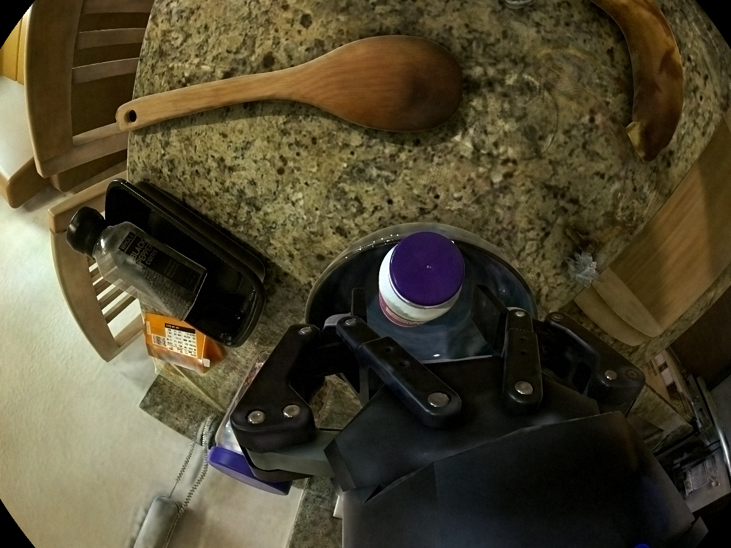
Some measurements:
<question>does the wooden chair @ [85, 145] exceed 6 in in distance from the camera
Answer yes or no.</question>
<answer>Yes.</answer>
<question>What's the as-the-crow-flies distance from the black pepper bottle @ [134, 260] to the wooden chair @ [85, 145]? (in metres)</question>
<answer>0.200 m.</answer>
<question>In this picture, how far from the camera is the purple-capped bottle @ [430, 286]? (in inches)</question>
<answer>5.7 in.</answer>
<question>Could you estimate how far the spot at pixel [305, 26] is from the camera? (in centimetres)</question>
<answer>15.3 cm.</answer>
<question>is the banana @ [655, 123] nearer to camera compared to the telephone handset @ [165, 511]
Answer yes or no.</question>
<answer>Yes.</answer>
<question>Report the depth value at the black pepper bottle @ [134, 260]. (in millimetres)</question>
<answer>240 mm.</answer>
